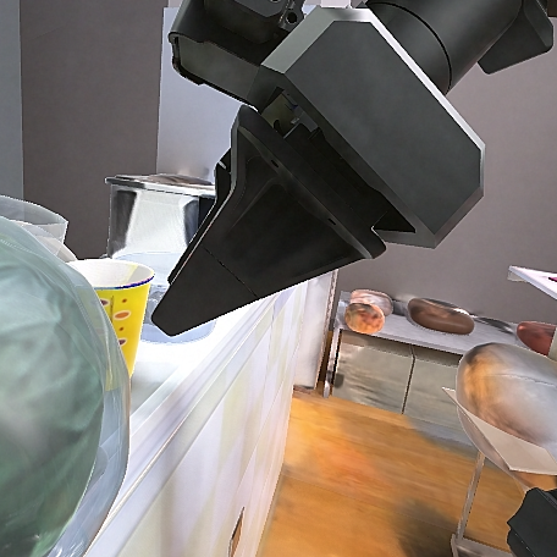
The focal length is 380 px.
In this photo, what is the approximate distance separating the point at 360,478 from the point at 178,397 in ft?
5.034

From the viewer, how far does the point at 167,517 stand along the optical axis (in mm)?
420

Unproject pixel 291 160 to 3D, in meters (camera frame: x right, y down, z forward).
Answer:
(0.003, -0.032, 0.100)

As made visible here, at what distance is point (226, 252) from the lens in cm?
12.3

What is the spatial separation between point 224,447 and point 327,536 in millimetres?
1015

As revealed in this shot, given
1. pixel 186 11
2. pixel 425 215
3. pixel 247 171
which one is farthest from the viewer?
pixel 186 11

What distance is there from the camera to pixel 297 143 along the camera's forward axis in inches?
3.99

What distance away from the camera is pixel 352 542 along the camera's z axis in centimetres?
138.0

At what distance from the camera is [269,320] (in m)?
0.807

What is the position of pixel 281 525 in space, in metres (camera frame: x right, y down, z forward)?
(-0.001, 0.854, 1.389)

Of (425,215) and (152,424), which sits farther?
(152,424)

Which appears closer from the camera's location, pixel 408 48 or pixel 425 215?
pixel 425 215

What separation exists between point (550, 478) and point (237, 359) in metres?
0.800

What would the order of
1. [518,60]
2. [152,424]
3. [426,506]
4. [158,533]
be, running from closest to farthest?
[518,60]
[152,424]
[158,533]
[426,506]

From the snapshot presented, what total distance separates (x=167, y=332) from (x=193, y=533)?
517mm

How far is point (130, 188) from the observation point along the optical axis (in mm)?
627

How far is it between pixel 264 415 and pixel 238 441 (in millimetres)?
253

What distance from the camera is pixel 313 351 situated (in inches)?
83.03

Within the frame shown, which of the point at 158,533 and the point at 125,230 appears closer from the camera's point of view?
the point at 158,533

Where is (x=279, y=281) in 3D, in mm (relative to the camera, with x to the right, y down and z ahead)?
(-1, 0, 126)

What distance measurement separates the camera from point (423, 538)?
1.452 m

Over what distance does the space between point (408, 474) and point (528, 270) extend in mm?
1056

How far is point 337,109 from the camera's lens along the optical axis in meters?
0.082
